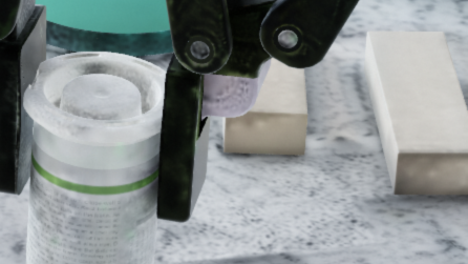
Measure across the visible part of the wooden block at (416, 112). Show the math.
True span ≈ 2.8 cm
Opposite edges: (376, 123), (464, 101)
Span in the image = √((464 − 376)² + (123 − 101)²) = 91 px
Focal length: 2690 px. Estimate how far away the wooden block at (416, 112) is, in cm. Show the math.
Distance from the camera = focal length × true span ÷ span in the image = 2690 × 2.8 ÷ 91 = 82.8 cm
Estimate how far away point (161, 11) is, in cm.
88.0
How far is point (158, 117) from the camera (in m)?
0.568
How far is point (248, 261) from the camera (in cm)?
76.2
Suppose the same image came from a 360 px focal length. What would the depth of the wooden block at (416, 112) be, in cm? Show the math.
Distance from the camera = focal length × true span ÷ span in the image = 360 × 2.8 ÷ 91 = 11.1 cm
